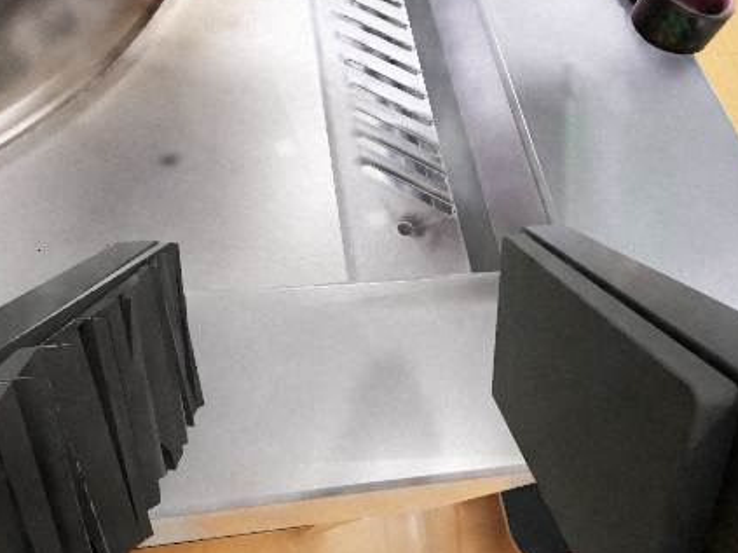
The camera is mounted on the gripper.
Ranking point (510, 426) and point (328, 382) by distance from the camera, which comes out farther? point (328, 382)
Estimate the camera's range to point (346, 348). 121mm
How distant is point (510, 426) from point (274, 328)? 63mm
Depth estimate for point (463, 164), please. 211mm
